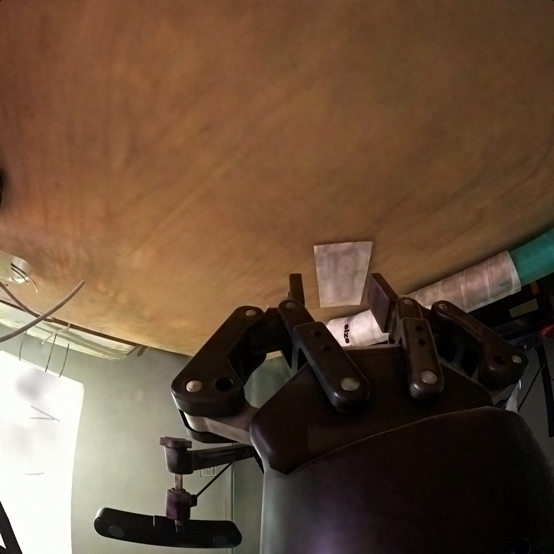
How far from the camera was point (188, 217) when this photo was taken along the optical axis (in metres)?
0.137

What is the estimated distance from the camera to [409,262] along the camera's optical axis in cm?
17.4

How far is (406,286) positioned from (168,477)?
4.519 feet

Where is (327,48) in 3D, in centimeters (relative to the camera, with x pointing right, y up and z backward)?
(1.6, 7.3, -6.3)

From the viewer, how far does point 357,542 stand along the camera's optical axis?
24 millimetres

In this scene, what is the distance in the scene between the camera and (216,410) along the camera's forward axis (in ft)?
0.245

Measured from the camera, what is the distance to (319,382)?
0.082 metres

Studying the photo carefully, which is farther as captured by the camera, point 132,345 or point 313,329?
point 132,345

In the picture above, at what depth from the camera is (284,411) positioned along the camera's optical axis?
0.072 metres

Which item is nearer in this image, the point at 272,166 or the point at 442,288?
the point at 272,166

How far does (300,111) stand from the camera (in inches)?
3.36

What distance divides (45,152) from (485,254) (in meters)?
0.285

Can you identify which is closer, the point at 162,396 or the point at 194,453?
the point at 194,453

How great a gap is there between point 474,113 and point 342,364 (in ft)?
0.365

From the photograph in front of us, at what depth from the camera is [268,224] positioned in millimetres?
143

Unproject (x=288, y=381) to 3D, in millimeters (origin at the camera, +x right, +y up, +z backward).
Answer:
(4, -35, -86)

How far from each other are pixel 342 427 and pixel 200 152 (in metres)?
0.112
